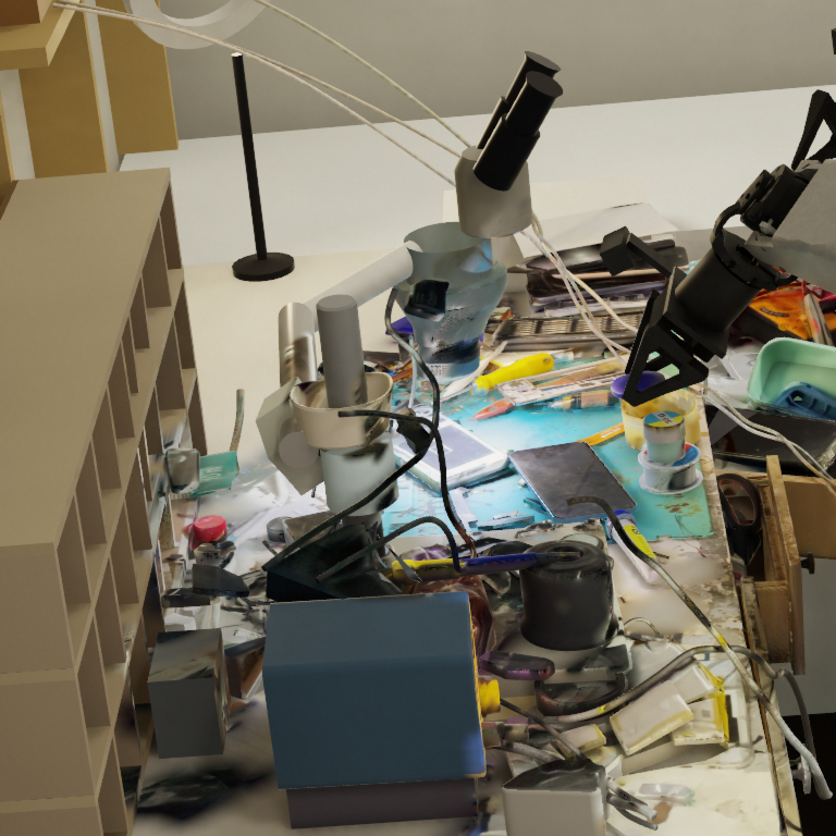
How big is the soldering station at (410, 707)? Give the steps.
Physical span ≈ 17.9 cm
Edges: (267, 717), (499, 701)
Apparent span = √((499 − 267)² + (717 − 701)²) = 233 px
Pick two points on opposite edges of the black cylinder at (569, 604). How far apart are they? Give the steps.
Physical span ≈ 9.1 cm
Edges: (568, 539), (570, 650)
Apparent span = √((570 − 568)² + (650 − 539)²) = 111 px
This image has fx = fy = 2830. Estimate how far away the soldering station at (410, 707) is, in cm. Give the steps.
Distance = focal length × physical span / apparent span = 2830 × 17.9 / 233 = 217.4 cm
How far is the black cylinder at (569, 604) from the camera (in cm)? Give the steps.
Distance = focal length × physical span / apparent span = 2830 × 9.1 / 111 = 232.0 cm
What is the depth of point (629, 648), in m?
2.194
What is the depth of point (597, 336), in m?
2.822
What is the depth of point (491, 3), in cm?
368.7
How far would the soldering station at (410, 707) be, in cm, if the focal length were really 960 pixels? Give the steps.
Distance = focal length × physical span / apparent span = 960 × 17.9 / 233 = 73.8 cm
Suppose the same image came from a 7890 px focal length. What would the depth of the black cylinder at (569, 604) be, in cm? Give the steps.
Distance = focal length × physical span / apparent span = 7890 × 9.1 / 111 = 646.8 cm
